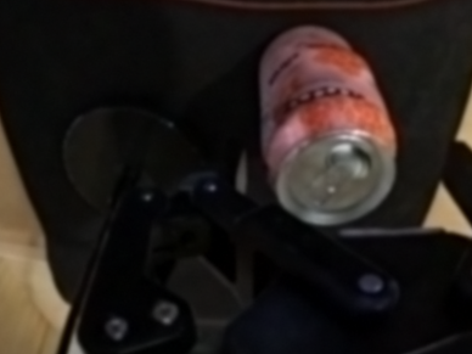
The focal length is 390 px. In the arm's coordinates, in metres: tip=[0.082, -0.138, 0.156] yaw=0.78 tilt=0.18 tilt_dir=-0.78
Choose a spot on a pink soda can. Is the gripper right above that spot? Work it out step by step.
Pink soda can: pixel (319, 89)
Where the gripper would land: (320, 56)
Gap right in the picture ~ -0.012 m
Gap up in the picture ~ 0.019 m, after correcting for the viewing angle (in raw pixels, the point is below the landing spot)
Picture right, in the arm's axes = (cos(yaw), sin(yaw)) = (cos(0.78), sin(0.78)) = (0.711, 0.703)
Picture up, in the arm's axes = (-sin(yaw), cos(yaw)) = (-0.703, 0.711)
Move = gap right * picture right + gap up * picture up = -0.012 * (0.711, 0.703) + 0.019 * (-0.703, 0.711) = (-0.022, 0.005) m
New position = tip + move = (0.082, -0.138) + (-0.022, 0.005) = (0.060, -0.133) m
Length of the move = sqrt((-0.022)**2 + 0.005**2) = 0.023 m
Lined up (within 0.02 m)? 0.023 >= 0.02, so no
